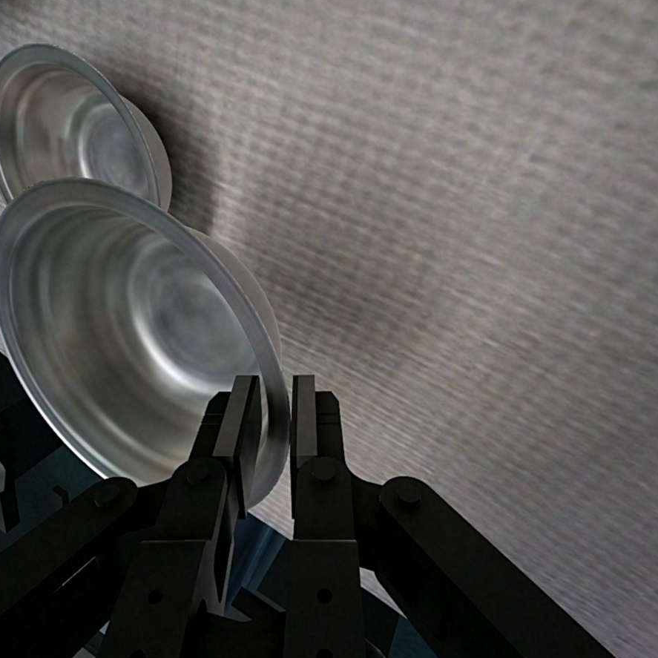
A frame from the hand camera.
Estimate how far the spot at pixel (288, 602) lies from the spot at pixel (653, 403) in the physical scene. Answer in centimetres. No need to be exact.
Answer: 23
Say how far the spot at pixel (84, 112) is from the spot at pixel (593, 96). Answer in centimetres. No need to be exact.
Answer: 28
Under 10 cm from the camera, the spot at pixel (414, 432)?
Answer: no
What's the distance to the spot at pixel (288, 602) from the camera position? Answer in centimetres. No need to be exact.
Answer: 7
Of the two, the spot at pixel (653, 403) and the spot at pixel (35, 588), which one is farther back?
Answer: spot at pixel (653, 403)
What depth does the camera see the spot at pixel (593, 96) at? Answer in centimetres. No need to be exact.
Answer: 19
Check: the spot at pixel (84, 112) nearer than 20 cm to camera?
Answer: no
